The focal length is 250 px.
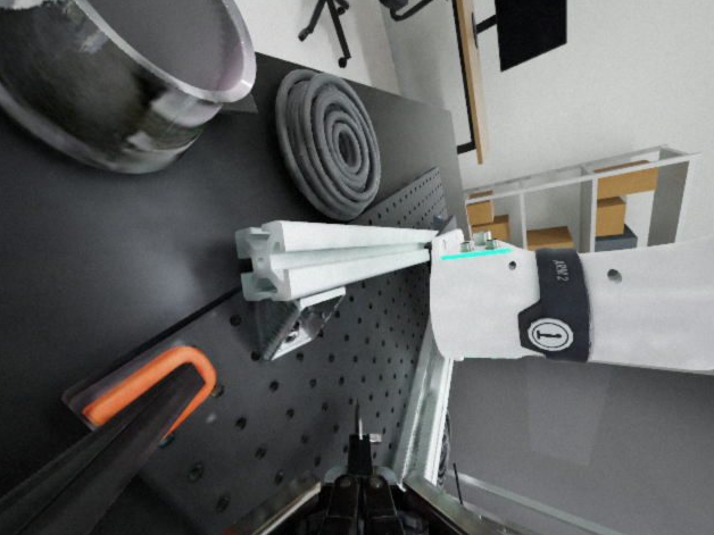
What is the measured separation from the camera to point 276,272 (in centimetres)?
12.7

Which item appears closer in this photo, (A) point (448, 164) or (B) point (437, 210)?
(B) point (437, 210)

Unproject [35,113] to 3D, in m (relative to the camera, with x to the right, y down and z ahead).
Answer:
(-0.103, -0.050, 0.081)

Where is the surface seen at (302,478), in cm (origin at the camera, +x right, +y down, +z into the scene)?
(-2.5, 9.9, 11.5)

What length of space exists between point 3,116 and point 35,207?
0.031 metres

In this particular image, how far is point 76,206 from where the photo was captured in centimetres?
10.0

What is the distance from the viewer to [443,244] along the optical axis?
329mm

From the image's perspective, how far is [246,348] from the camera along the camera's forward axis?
0.142 meters

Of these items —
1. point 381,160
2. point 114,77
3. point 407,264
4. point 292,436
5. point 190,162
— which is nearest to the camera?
point 114,77

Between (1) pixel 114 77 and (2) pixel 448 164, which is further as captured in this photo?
(2) pixel 448 164

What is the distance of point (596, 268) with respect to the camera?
0.227 meters

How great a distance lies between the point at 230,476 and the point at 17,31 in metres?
0.184

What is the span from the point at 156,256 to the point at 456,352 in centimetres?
30.3

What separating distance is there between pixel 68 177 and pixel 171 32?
0.072 metres

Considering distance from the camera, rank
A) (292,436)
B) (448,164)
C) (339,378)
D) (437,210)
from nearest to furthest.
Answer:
(292,436) < (339,378) < (437,210) < (448,164)

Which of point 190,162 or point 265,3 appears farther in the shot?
point 265,3

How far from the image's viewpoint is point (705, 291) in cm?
18.3

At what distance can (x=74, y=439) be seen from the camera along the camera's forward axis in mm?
95

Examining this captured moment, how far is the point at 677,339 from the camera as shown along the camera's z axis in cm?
19.2

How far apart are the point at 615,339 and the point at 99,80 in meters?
0.348

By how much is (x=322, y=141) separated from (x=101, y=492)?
0.204 m

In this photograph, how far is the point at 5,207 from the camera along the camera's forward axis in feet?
0.283

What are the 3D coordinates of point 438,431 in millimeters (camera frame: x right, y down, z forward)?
(99, 199, 299)
